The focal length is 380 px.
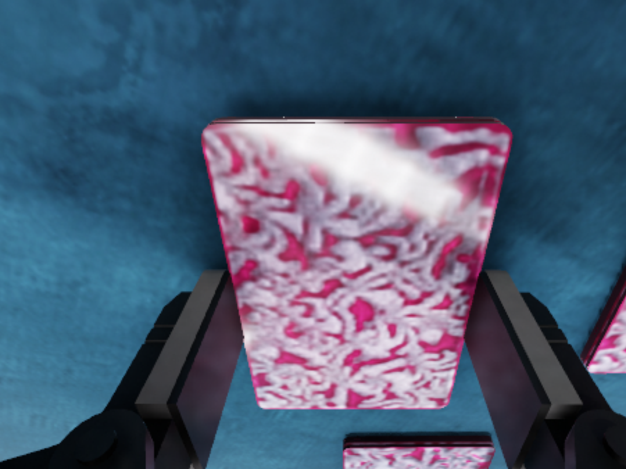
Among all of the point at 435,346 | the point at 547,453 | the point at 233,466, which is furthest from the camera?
the point at 233,466

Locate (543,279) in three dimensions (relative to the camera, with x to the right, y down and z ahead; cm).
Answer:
(6.4, 1.3, 10.0)

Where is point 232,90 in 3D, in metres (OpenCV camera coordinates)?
(-0.016, -0.029, 0.080)

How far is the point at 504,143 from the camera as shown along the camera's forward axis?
69 millimetres

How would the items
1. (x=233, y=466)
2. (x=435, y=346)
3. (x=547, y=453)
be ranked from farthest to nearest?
(x=233, y=466) → (x=435, y=346) → (x=547, y=453)

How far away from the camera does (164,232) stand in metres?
0.101

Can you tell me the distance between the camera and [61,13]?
75 mm

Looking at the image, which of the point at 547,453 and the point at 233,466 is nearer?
the point at 547,453

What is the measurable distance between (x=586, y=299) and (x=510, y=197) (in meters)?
0.044

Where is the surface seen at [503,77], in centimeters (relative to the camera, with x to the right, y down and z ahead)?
(3.8, -3.2, 7.3)

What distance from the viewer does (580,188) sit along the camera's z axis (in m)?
0.084

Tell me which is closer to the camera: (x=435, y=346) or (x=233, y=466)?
(x=435, y=346)

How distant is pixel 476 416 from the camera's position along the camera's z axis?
0.451 ft

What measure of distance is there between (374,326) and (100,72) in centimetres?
8.2

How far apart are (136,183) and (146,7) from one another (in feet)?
0.124

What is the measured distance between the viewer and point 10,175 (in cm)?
9.5

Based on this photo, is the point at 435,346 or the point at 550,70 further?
the point at 435,346

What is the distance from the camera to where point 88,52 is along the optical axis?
3.08 inches

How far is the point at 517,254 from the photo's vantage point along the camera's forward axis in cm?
9.6

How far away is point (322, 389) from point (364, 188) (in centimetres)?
6.6

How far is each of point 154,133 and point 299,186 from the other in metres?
0.035

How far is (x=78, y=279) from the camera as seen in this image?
112 millimetres

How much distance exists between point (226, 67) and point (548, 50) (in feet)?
0.207
